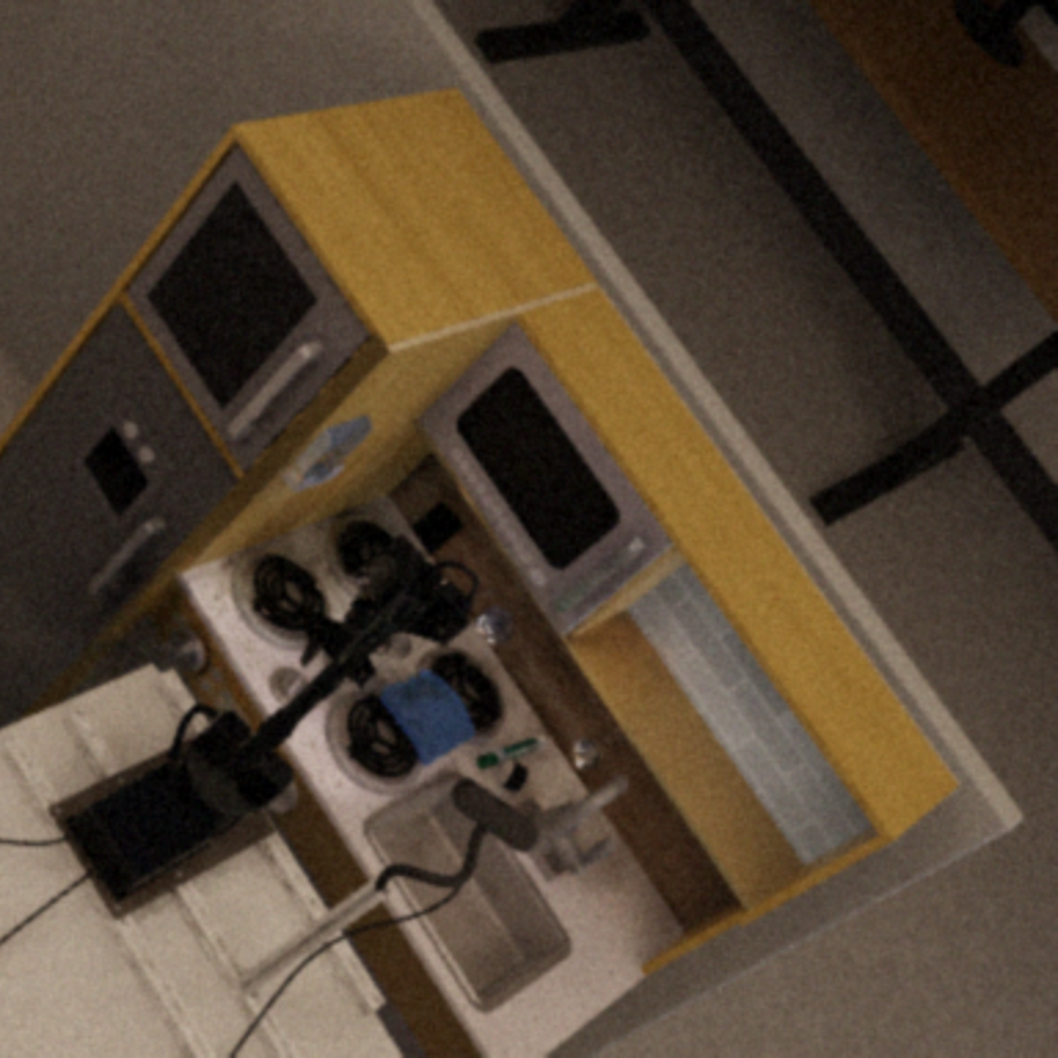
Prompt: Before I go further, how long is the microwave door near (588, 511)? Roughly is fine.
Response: 1 foot.

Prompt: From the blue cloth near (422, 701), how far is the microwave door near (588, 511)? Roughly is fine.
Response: 1 foot.

